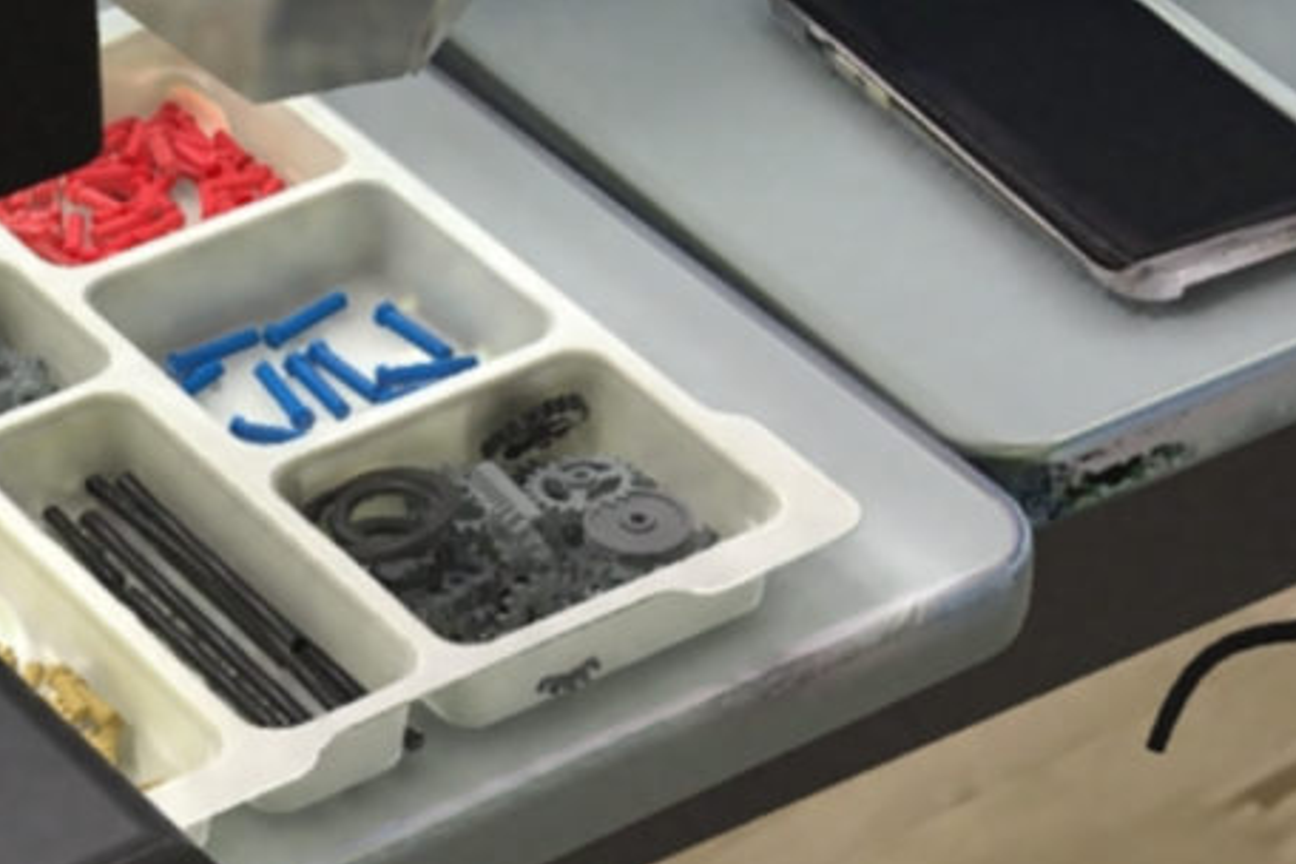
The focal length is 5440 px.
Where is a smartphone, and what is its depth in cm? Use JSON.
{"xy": [1095, 132], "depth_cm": 131.8}
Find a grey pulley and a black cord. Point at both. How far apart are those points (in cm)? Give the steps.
Grey pulley: at (663, 518), depth ≈ 118.9 cm
Black cord: at (1209, 655), depth ≈ 128.1 cm
Gap across the image ≈ 13.6 cm
Depth gap = 128.1 − 118.9 = 9.2 cm
Distance = √(gap across the image² + depth gap²) = √(13.6² + 9.2²) = 16.4 cm
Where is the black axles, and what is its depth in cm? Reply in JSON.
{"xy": [200, 555], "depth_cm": 118.8}
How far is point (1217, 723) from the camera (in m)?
2.153
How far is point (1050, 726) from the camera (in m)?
2.152
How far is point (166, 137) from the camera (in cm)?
132.3
